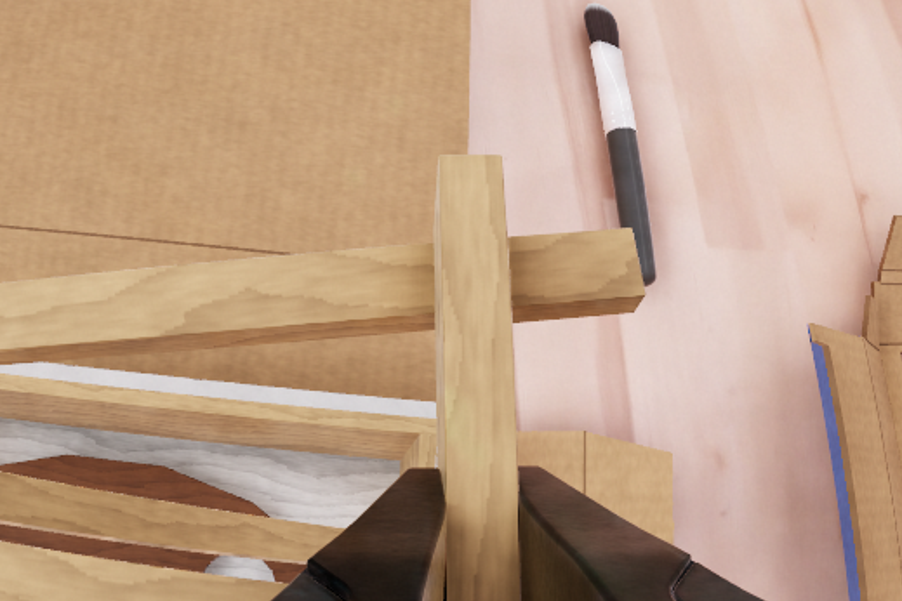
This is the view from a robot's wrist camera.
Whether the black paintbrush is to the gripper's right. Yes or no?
Yes
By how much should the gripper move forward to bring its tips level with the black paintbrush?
Looks like 23.6 cm.
